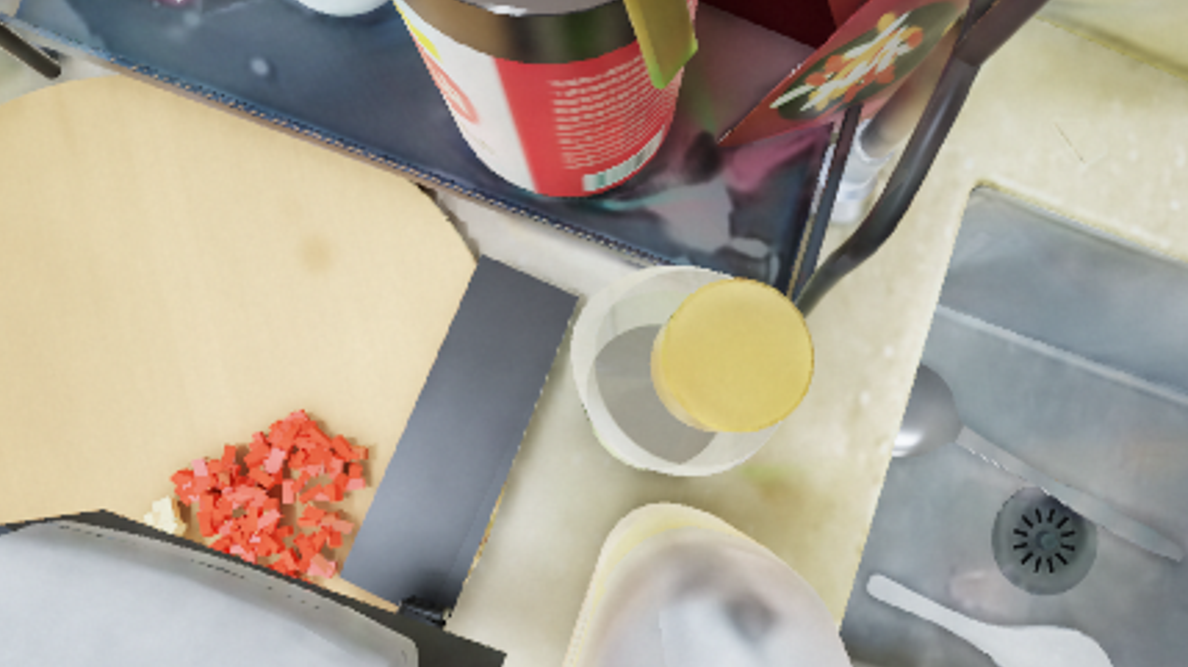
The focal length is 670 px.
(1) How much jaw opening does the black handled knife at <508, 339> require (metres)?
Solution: 0.06
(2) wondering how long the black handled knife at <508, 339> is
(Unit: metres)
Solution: 0.18
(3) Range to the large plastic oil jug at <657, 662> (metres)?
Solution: 0.17
